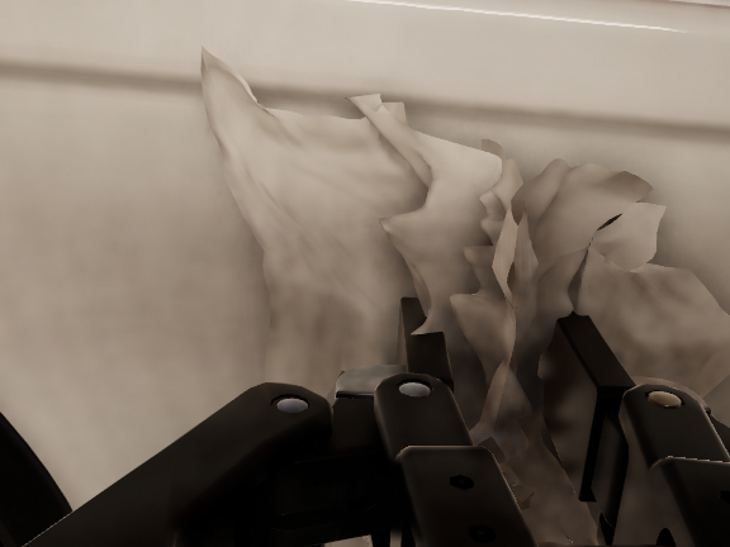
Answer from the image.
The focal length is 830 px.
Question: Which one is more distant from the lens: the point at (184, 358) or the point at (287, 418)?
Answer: The point at (184, 358)

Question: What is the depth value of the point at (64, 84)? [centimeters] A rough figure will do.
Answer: 16 centimeters

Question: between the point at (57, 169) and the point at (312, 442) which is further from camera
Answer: The point at (57, 169)

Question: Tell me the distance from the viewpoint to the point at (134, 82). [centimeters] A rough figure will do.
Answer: 15 centimeters

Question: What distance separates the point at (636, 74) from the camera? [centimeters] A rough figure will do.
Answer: 15 centimeters

